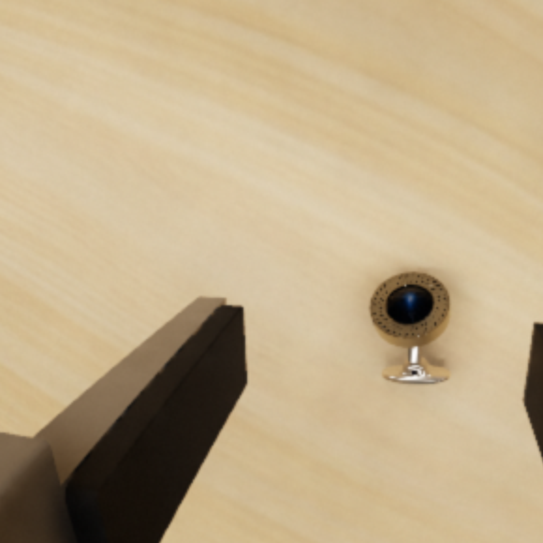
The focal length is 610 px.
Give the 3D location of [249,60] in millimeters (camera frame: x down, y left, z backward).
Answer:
(-48, 6, -133)

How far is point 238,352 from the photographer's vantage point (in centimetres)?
8.3

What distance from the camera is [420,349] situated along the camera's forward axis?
0.137m

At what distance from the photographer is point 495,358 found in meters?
0.138

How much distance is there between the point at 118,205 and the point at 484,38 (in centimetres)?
9.5

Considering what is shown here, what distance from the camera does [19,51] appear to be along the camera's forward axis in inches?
5.70

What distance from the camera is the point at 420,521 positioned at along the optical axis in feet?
0.510

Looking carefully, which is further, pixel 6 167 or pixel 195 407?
pixel 6 167

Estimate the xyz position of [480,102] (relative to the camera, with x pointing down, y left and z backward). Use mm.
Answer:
(-38, -44, -123)

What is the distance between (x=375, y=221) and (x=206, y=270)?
0.043 metres

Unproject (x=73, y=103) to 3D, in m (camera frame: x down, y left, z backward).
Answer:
(-0.042, 0.051, -0.145)

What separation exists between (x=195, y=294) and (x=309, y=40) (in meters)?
0.067

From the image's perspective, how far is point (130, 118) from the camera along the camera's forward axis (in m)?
0.143

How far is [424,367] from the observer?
137 mm

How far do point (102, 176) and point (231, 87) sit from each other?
4.0 centimetres

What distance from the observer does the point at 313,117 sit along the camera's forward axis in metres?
0.133

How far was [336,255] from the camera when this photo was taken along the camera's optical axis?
14.0cm

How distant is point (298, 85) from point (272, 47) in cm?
1.1

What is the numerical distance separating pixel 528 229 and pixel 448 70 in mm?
40
